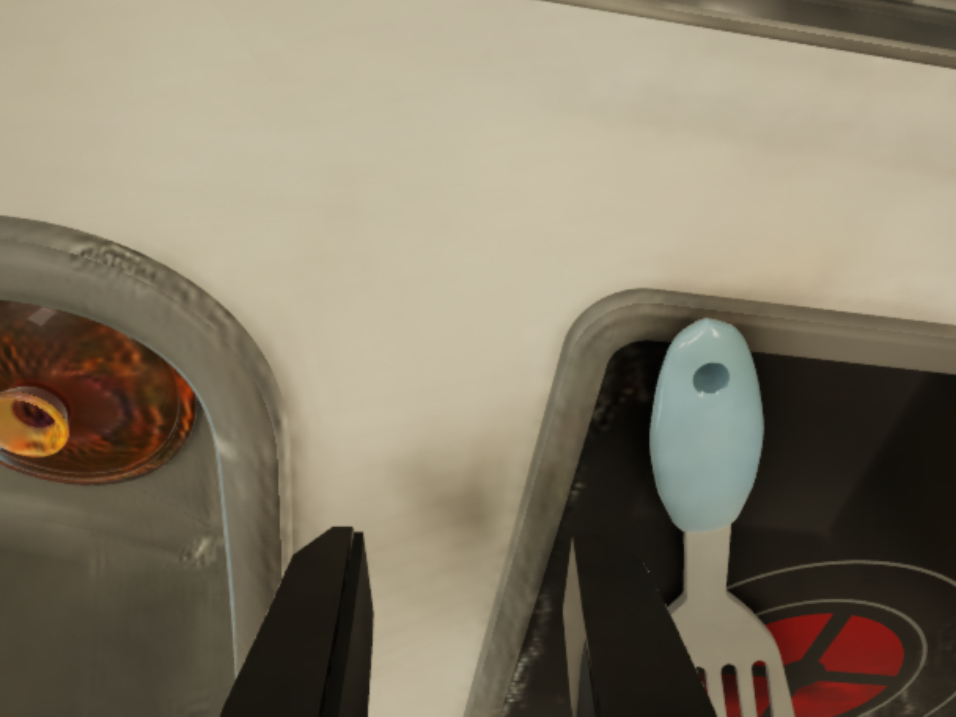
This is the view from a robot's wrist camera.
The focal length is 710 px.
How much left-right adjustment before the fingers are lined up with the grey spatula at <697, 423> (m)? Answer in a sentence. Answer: The left/right gap between the gripper fingers and the grey spatula at <697, 423> measures 0.039 meters to the right.
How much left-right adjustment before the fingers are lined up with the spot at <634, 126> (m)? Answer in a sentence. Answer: The left/right gap between the gripper fingers and the spot at <634, 126> measures 0.025 meters to the right.
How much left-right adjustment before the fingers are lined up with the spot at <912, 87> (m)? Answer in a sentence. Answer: The left/right gap between the gripper fingers and the spot at <912, 87> measures 0.066 meters to the right.
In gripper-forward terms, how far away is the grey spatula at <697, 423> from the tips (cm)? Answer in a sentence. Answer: Ignoring sideways offset, the grey spatula at <697, 423> is ahead of the fingertips along the tool axis by 1.4 centimeters.
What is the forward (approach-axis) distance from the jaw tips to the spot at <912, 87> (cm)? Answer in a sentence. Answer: The gripper's remaining advance to be level with the spot at <912, 87> is 3.0 centimeters.
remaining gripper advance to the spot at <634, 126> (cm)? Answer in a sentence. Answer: The along-axis distance from the fingertips to the spot at <634, 126> works out to 2.9 centimeters.
